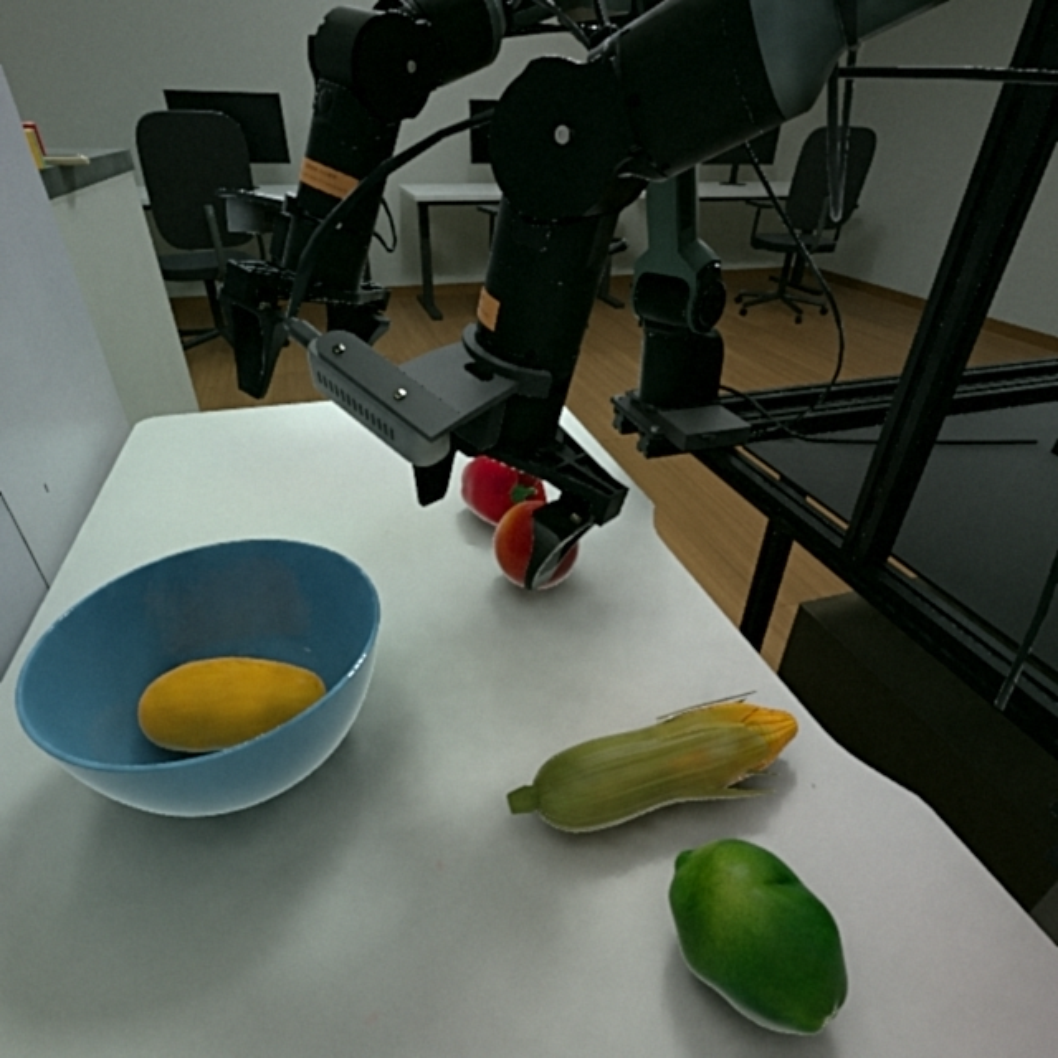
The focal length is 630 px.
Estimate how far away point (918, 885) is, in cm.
36.2
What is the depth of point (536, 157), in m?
0.262
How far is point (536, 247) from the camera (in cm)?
28.5
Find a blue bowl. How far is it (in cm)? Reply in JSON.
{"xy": [303, 597], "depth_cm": 47.7}
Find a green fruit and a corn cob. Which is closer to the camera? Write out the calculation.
Green fruit: pixel (744, 928), depth ≈ 28.3 cm
Corn cob: pixel (731, 751), depth ≈ 38.5 cm
Depths: 28.3 < 38.5
Answer: green fruit
